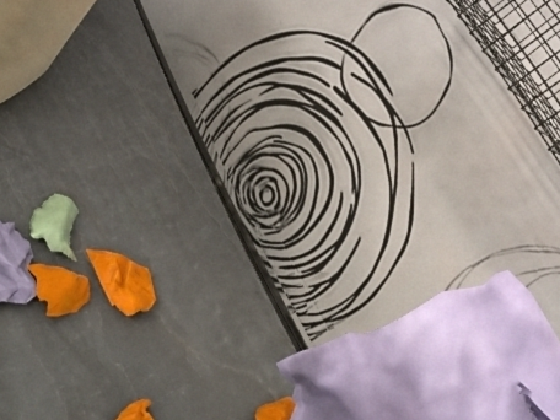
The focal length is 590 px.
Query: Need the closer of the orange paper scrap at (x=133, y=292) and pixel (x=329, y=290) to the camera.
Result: orange paper scrap at (x=133, y=292)
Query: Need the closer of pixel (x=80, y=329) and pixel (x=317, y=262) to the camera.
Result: pixel (x=80, y=329)
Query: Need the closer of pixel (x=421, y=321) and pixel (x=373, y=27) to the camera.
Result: pixel (x=421, y=321)
